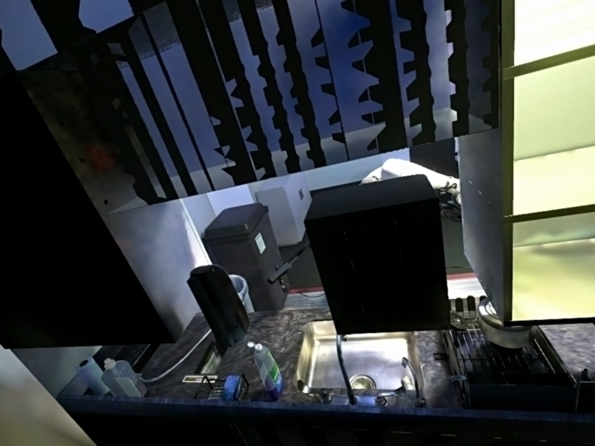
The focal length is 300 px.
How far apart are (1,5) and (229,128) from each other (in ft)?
3.284

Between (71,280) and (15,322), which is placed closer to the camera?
(71,280)

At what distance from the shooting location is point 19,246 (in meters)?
0.944

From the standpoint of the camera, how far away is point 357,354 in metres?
1.499

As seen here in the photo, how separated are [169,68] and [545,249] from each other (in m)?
1.285

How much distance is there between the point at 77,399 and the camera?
1.393m

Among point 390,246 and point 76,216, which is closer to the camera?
point 390,246

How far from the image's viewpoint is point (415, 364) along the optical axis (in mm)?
1362

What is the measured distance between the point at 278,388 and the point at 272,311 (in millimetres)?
548

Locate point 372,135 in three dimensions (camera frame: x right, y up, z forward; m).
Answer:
(0.196, 0.231, 0.793)

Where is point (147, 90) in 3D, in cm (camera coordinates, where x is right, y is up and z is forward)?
(-32.8, 28.9, 64.2)

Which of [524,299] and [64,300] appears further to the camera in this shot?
[64,300]

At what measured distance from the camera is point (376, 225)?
2.248ft

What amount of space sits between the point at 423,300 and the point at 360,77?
2.092 feet

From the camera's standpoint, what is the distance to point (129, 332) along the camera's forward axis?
3.405 feet

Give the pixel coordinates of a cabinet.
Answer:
[580, 278]

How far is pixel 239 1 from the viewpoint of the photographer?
535mm

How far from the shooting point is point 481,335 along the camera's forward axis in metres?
1.231

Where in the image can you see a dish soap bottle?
(268, 377)
